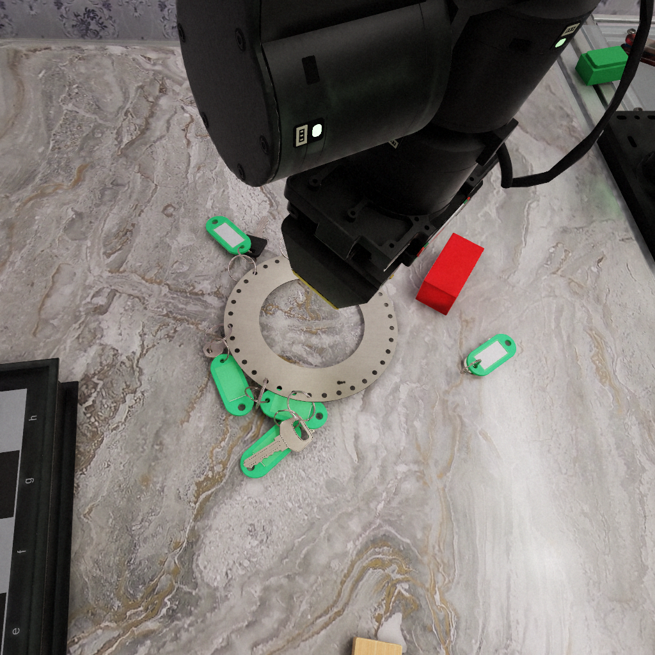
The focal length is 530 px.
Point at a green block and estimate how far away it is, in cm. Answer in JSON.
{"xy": [601, 63], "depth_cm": 59.9}
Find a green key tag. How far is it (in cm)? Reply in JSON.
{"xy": [489, 357], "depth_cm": 42.6}
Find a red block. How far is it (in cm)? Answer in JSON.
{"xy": [458, 253], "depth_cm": 44.1}
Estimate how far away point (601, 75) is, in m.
0.608
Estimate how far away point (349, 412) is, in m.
0.398
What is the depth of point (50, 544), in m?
0.319
